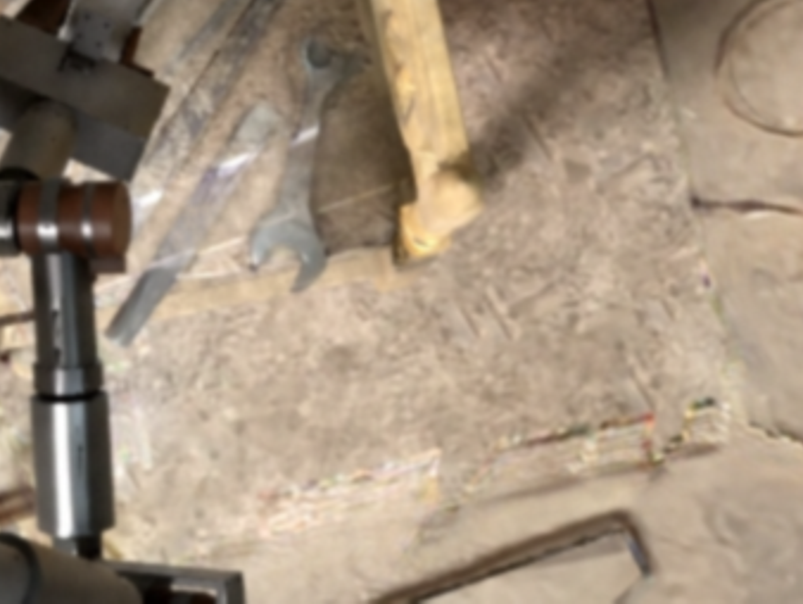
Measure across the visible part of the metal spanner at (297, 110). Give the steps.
Actual span ≈ 16.6 cm
Edges: (287, 242), (304, 38)
Span in pixels = √((304 − 287)² + (242 − 38)²) = 205 px
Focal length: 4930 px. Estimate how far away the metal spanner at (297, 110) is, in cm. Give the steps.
Depth = focal length × actual span / span in pixels = 4930 × 16.6 / 205 = 399.2 cm
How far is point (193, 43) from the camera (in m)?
3.999
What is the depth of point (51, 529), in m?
3.591
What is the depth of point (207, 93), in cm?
399.5
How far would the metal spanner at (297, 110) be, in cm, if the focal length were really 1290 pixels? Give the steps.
Depth = focal length × actual span / span in pixels = 1290 × 16.6 / 205 = 104.5 cm
